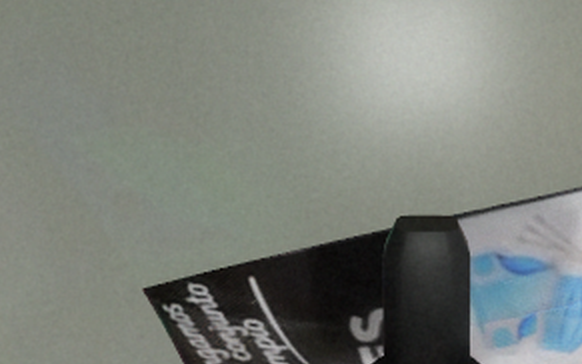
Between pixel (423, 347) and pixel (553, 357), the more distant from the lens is pixel (553, 357).
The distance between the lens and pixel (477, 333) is 7 in.
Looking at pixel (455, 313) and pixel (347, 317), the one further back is pixel (347, 317).
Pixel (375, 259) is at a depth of 7 in.
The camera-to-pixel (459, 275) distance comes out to 4 in.
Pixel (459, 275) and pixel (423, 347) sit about 1 in from each other.
